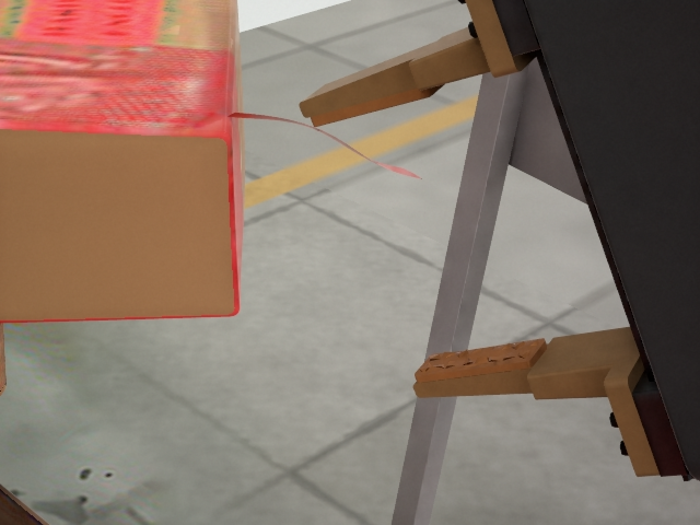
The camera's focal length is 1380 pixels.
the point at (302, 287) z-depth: 2.274 meters.
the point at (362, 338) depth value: 2.144 meters.
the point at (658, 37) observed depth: 0.279 meters.
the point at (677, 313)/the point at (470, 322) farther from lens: The point at (470, 322).
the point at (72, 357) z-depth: 2.065 meters.
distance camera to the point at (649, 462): 0.331 meters.
